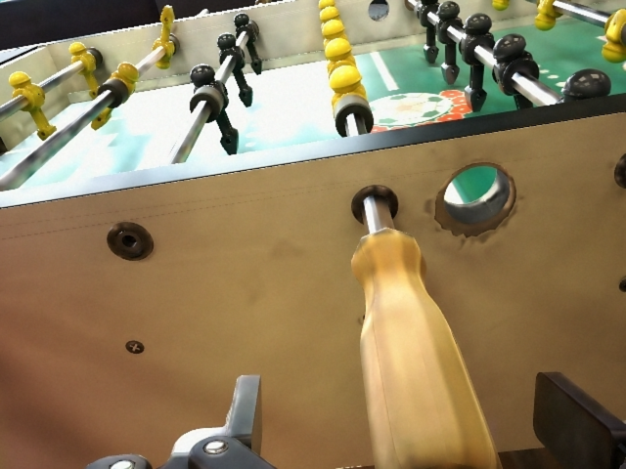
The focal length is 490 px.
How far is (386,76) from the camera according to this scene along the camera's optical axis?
767mm

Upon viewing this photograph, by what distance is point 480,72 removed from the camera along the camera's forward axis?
543 millimetres

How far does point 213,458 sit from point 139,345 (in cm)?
26.5

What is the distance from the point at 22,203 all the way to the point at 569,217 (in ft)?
1.061

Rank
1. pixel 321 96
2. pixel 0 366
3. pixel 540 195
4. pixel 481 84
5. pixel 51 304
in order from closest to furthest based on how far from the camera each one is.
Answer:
pixel 540 195 → pixel 51 304 → pixel 0 366 → pixel 481 84 → pixel 321 96

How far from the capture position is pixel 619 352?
35.3 centimetres

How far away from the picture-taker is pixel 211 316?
330 mm

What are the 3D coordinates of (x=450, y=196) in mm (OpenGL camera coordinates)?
(120, 33, -427)

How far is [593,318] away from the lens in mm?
335

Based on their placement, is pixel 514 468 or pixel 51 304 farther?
pixel 514 468

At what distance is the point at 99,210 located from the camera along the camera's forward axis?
0.937 feet

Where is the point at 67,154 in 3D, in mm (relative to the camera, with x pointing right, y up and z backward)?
(-351, 114, -698)

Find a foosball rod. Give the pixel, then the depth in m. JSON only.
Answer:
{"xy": [478, 45], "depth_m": 0.519}

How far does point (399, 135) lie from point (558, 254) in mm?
129

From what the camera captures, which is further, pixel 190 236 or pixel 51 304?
pixel 51 304

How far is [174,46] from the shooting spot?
0.882 metres

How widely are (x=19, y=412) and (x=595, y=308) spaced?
0.434 metres

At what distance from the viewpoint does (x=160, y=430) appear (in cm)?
39.6

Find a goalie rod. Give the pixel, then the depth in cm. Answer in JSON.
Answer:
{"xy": [25, 93], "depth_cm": 68.6}
